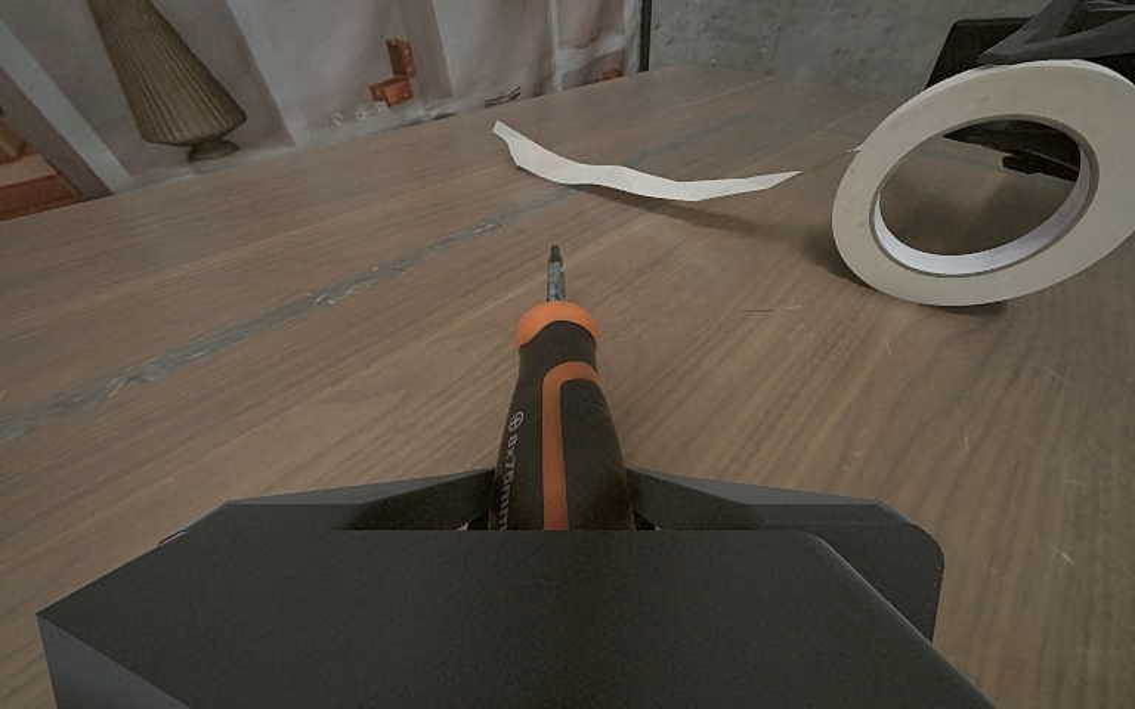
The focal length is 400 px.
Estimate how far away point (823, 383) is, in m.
0.20
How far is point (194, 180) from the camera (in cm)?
36.3
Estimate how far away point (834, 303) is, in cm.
24.2
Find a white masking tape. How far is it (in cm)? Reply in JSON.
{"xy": [1044, 93], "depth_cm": 17.0}
